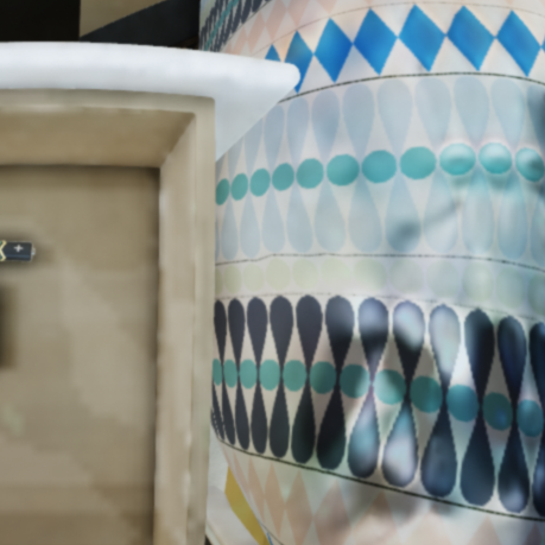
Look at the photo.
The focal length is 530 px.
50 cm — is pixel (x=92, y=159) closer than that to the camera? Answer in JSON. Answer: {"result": true}
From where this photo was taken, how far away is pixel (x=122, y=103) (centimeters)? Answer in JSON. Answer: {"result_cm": 18.1}
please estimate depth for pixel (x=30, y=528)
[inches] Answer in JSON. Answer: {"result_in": 9.0}
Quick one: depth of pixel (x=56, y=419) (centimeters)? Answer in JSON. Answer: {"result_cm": 23.9}
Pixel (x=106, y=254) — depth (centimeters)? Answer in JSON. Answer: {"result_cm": 25.4}
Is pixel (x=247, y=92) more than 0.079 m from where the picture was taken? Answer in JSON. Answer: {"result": true}
